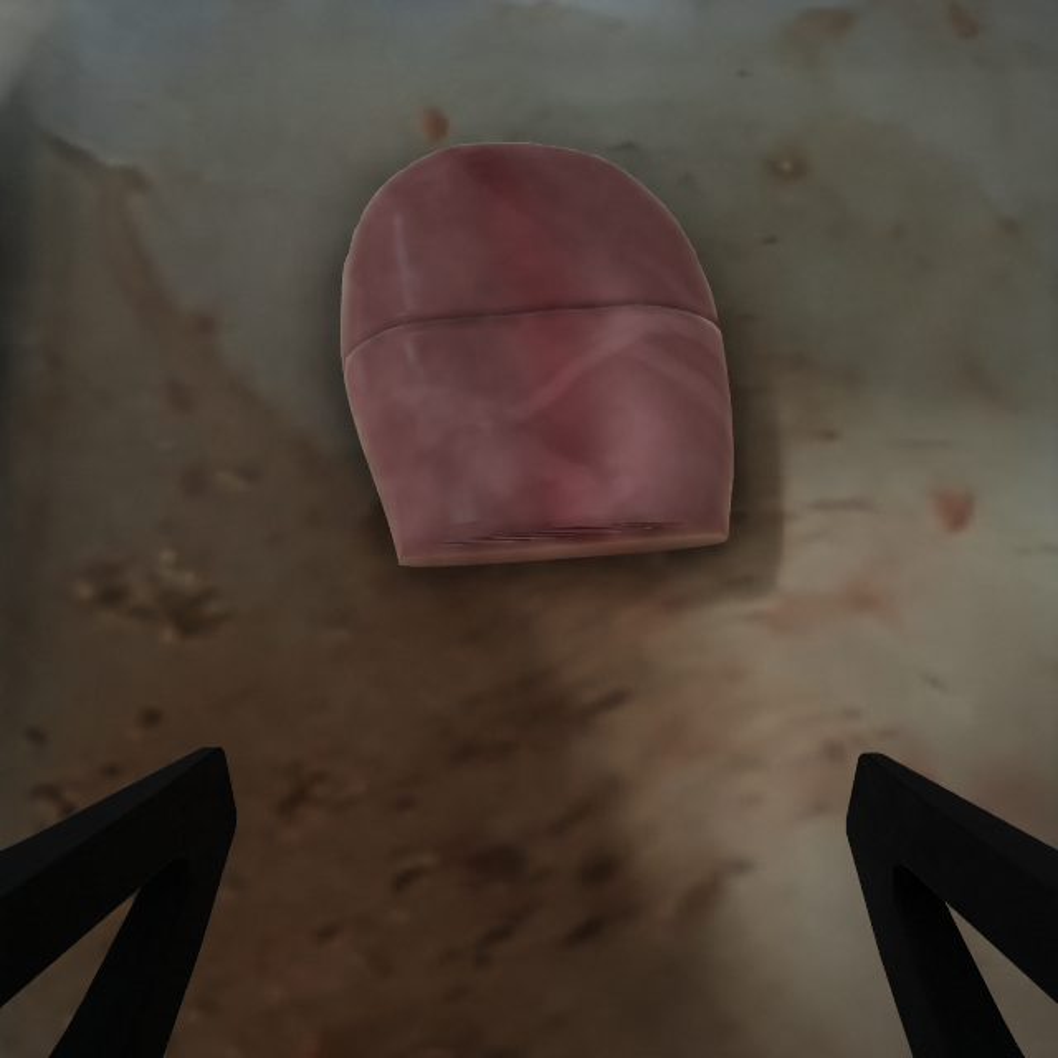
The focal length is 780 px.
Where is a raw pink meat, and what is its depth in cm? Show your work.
Position in the image: (627, 433)
Endpoints: (362, 449), (731, 421)
Size in pixels = sqrt((731 - 362)^2 + (449 - 421)^2) = 370 px
True size: about 8.0 cm
Depth = focal length * true size / size in pixels = 780 * 8.0 / 370 = 16.9 cm
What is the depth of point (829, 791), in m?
0.168
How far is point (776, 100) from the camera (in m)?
0.212
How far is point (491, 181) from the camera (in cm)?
17.2
